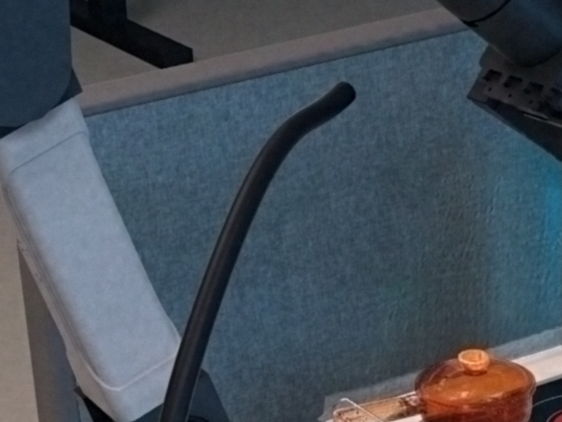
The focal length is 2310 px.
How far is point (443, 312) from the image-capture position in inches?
75.88

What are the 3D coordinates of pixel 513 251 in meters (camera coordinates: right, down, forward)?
(0.197, 0.034, 1.952)

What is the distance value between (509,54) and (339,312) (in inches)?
20.22

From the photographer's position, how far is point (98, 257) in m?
1.285

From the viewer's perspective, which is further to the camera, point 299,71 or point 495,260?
point 495,260

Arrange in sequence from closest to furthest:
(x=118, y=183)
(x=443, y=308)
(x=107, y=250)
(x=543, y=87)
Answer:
(x=107, y=250), (x=543, y=87), (x=118, y=183), (x=443, y=308)

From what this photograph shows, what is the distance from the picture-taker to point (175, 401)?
1.012m

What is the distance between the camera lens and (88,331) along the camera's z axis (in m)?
1.296

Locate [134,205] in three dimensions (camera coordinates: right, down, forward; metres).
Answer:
(-0.111, -0.004, 1.753)

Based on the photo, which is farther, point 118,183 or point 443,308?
point 443,308

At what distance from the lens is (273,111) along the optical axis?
1.799 meters

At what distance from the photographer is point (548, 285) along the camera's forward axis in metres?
1.980

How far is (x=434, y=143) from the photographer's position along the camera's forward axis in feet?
6.186

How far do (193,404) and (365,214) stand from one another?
557 mm

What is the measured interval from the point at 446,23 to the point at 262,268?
25.0 cm

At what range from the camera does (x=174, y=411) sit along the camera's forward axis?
101.1cm

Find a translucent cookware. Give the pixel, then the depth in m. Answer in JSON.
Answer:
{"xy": [458, 387], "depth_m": 1.652}

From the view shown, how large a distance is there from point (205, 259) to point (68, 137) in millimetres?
557
